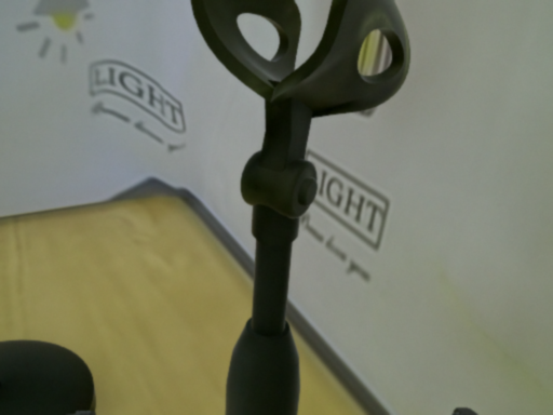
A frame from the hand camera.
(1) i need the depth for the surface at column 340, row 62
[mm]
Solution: About 122 mm
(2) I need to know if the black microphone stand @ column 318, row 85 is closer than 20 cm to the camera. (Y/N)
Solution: Y
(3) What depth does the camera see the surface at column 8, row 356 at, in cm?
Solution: About 33.9 cm
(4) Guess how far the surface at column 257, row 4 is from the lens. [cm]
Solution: About 14.6 cm
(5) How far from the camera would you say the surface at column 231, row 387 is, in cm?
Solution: About 17.0 cm
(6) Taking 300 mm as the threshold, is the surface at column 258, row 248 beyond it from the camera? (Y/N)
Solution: N
